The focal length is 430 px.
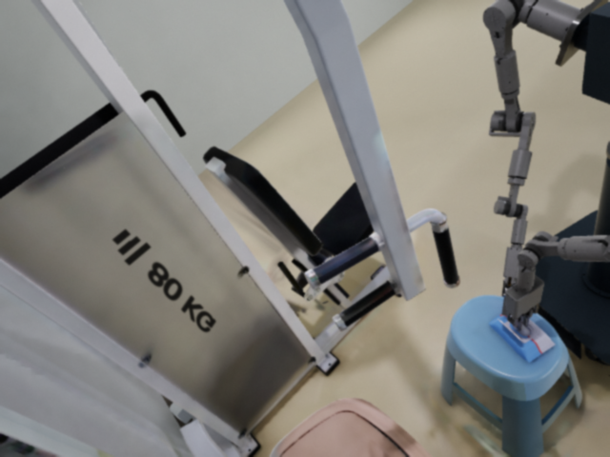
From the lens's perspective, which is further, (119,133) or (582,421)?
(582,421)

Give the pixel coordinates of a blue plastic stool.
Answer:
[523, 394]

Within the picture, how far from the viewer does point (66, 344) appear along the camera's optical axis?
5.367 feet

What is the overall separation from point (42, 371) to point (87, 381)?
0.858 ft

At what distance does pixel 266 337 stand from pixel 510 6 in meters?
1.340

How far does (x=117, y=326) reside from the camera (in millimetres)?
1233

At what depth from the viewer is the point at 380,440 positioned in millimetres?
1164

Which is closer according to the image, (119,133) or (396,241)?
(396,241)

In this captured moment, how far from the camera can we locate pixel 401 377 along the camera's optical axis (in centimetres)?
183.9

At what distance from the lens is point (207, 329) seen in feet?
4.774

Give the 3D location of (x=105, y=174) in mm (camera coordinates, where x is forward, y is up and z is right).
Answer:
(1049, 132, -489)

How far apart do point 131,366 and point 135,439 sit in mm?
362

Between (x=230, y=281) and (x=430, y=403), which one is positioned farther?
(x=430, y=403)

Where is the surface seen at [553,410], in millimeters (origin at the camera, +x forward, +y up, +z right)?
(1398, -596, 810)

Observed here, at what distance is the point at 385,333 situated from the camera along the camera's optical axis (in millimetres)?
2002

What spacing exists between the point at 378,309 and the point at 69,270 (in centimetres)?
142.6

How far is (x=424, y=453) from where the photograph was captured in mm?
1132

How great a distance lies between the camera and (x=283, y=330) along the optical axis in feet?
5.620
